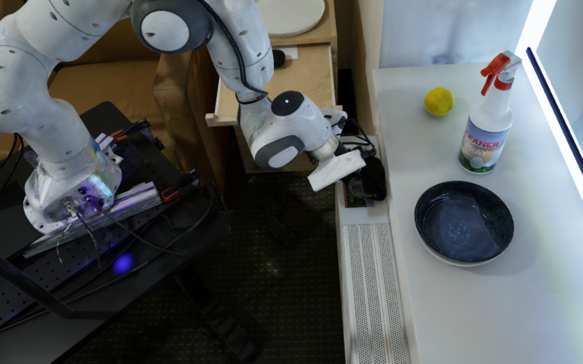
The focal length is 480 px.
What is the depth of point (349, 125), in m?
2.25
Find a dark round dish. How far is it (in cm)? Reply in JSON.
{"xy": [445, 220], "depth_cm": 98.5}
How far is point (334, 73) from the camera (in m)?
1.57
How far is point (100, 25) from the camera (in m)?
0.74
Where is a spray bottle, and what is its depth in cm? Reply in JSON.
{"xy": [481, 136], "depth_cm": 96.7}
